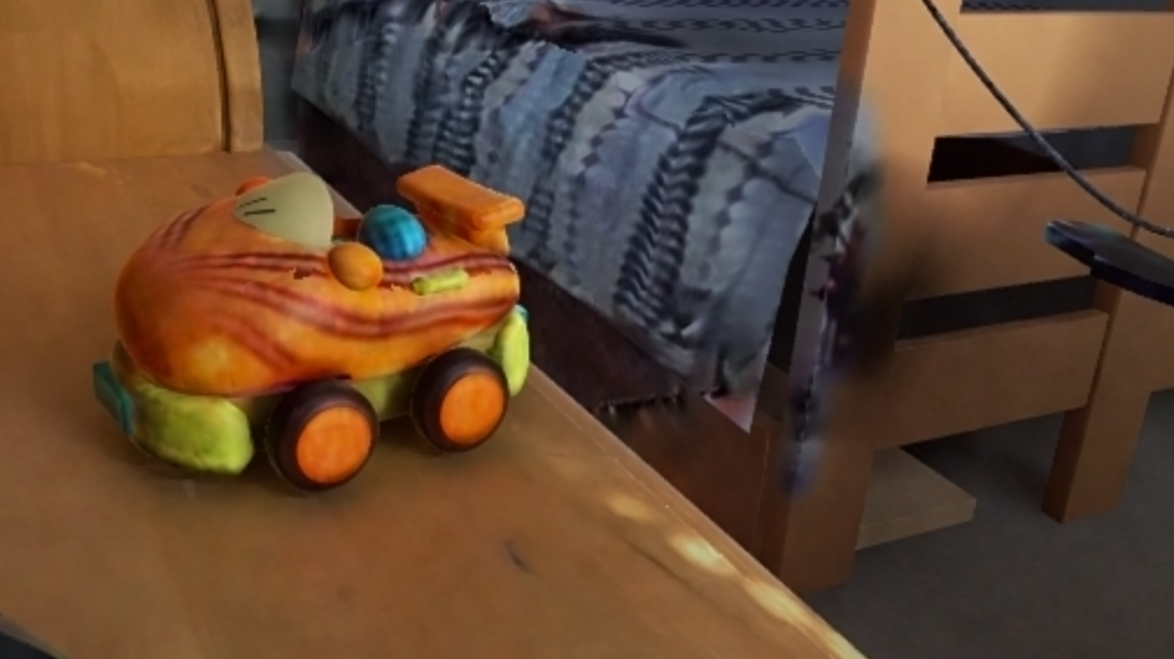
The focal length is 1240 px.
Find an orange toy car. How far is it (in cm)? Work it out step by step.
Position in the image: (296, 315)
Edges: (114, 342), (526, 321)
Size in pixels = √((526 − 114)² + (342 − 321)²) = 413 px
Actual size ≈ 11.4 cm
Depth = focal length × actual size / size in pixels = 1240 × 11.4 / 413 = 34.2 cm
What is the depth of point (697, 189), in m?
1.598
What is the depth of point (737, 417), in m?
1.503
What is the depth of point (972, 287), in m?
1.517
